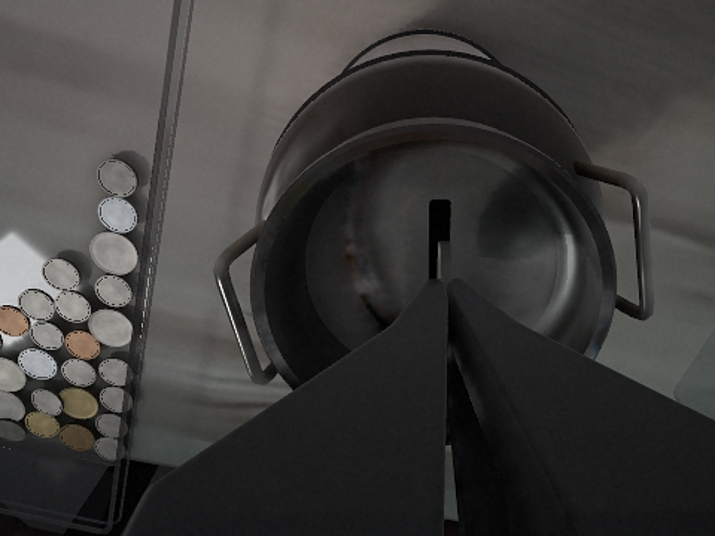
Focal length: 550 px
fingertips to the silver coin at 69,304 along approach axis (cm) = 15.3
jaw alignment to the bronze coin at 70,438 (cm) = left: 21.6, then down: 19.8
the clear plastic tray at 21,79 sideways distance from gripper (cm) = left: 18.2
TCP to the bronze coin at 70,438 along tool axis (cm) = 14.5
the silver coin at 69,304 sideways correction (cm) = left: 19.1
